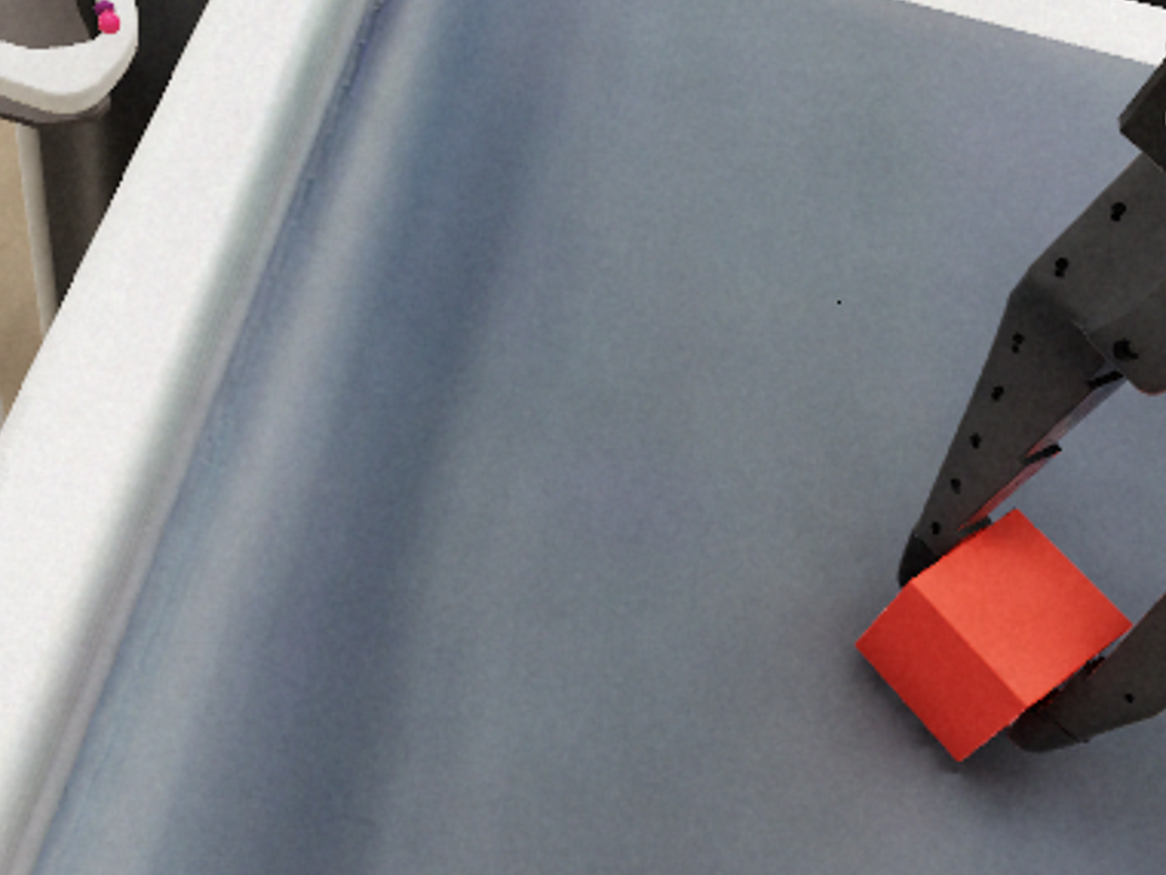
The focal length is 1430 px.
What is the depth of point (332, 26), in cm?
33.3
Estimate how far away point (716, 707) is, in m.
0.280
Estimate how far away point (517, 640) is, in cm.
28.3
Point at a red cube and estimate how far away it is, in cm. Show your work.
Pixel: (974, 676)
Opposite edges: (902, 698), (1070, 565)
Size in the image = √((1070 - 902)² + (698 - 565)²) = 214 px
Physical size ≈ 4.1 cm
Depth = focal length × physical size / size in the image = 1430 × 4.1 / 214 = 27.4 cm
